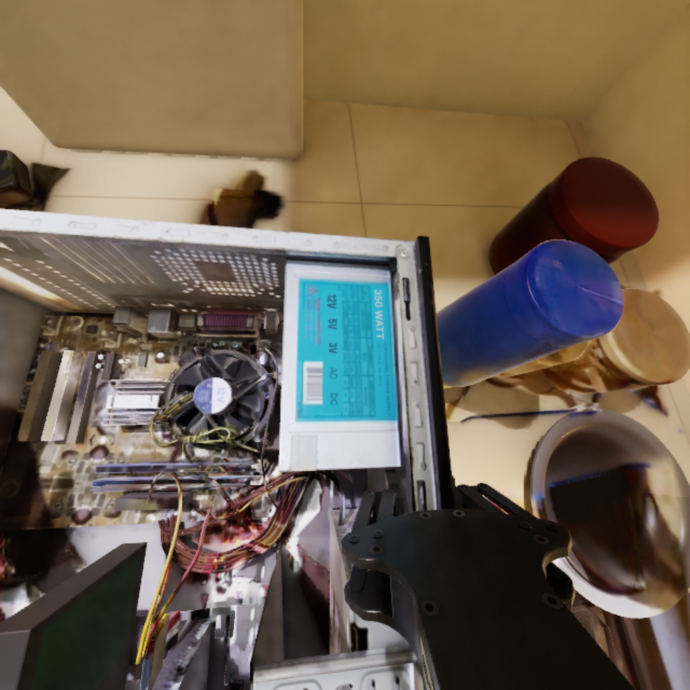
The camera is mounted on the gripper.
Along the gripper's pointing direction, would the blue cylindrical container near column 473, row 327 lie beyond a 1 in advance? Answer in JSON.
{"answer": true}
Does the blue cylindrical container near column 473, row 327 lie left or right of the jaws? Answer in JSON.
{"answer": "right"}
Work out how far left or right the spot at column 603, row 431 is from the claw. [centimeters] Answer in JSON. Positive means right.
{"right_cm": 27.1}
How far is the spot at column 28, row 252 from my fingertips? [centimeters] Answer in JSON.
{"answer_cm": 31.3}
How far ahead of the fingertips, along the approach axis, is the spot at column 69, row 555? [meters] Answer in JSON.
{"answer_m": 0.071}
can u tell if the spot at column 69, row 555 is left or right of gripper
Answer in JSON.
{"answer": "left"}
